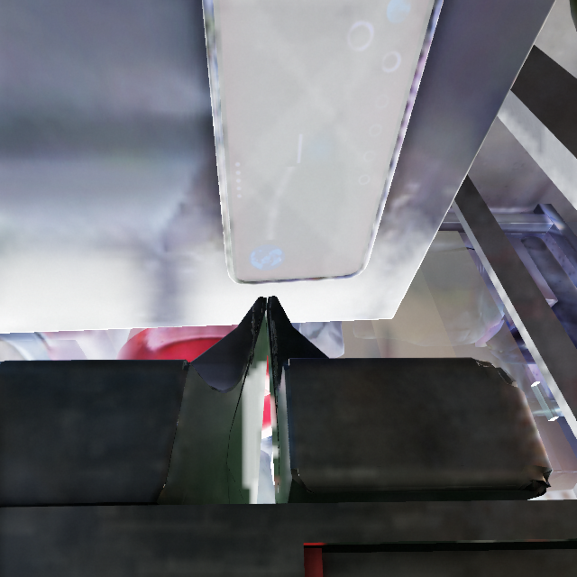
Find the depth of the surface at (x=442, y=228). [millimeters]
Answer: 1246 mm.
Find the depth of the surface at (x=132, y=341). [millimeters]
Answer: 328 mm.
Find the depth of the surface at (x=101, y=206). [millimeters]
Answer: 188 mm.
Find the depth of the surface at (x=218, y=161). [millimeters]
Answer: 167 mm.
